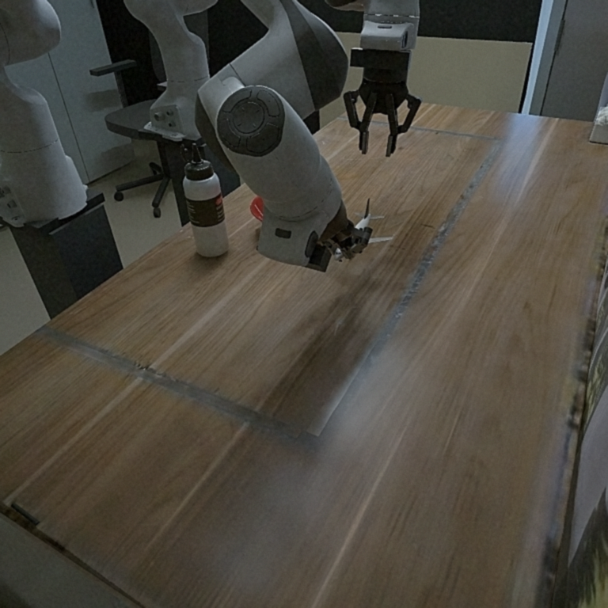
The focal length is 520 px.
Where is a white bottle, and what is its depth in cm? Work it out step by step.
Pixel: (202, 206)
Edge pixels: (189, 218), (223, 211)
Size in pixels = √((223 − 189)² + (218 − 211)²) = 35 px
Physical size ≈ 6.0 cm
Distance = focal length × physical size ÷ size in pixels = 520 × 6.0 ÷ 35 = 89.1 cm
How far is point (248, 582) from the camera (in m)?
0.48
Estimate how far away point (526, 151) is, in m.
1.25
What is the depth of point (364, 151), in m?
0.93
